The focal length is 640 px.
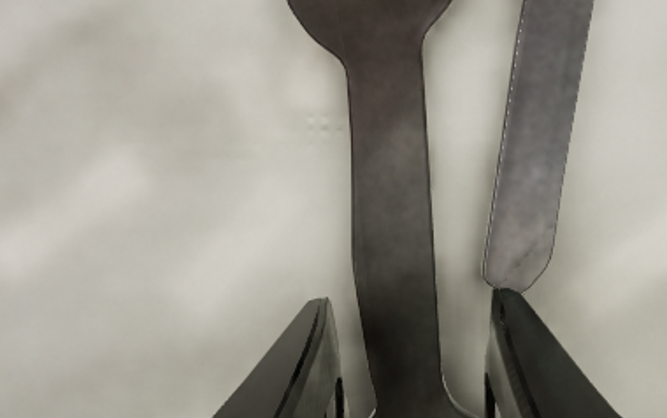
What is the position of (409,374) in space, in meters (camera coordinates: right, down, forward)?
(0.014, 0.031, 0.120)

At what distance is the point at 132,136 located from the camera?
0.13 metres

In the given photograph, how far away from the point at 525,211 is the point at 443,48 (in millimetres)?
35

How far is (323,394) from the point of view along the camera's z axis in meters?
0.09

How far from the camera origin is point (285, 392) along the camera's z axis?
0.246ft

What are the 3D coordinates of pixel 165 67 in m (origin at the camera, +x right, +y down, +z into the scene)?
(-0.032, -0.028, 0.129)

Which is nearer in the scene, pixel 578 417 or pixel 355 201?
pixel 578 417

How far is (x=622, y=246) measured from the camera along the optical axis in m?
0.12

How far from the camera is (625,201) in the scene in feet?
0.39

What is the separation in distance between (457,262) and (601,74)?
1.81 inches

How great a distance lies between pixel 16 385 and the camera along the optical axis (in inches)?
5.34

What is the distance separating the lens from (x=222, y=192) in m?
0.13

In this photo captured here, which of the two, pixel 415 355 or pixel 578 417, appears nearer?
pixel 578 417

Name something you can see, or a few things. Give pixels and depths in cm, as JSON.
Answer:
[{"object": "dark open end spanner", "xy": [351, 18], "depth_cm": 11.9}, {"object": "long grey spanner", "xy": [560, 25], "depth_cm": 11.4}]

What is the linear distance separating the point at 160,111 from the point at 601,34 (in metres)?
0.09

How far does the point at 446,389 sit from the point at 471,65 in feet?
0.20

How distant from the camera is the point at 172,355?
0.430 ft
